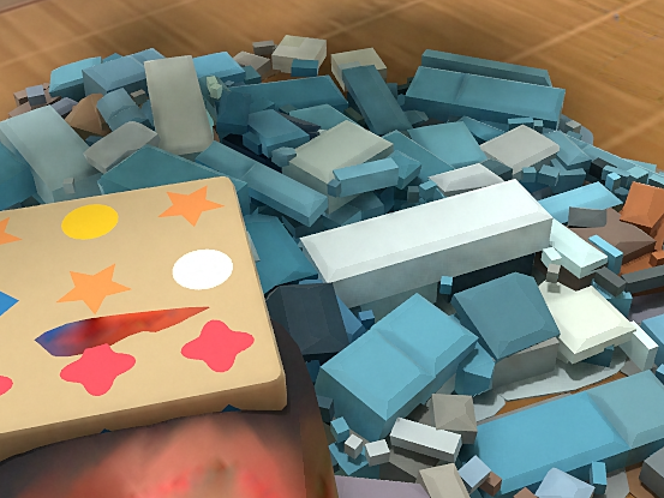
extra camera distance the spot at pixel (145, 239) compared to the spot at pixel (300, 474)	0.9 inches
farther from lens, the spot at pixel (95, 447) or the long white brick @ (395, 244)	the long white brick @ (395, 244)
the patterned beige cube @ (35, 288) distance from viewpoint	6.1 inches
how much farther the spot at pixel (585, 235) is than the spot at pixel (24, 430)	3.9 inches
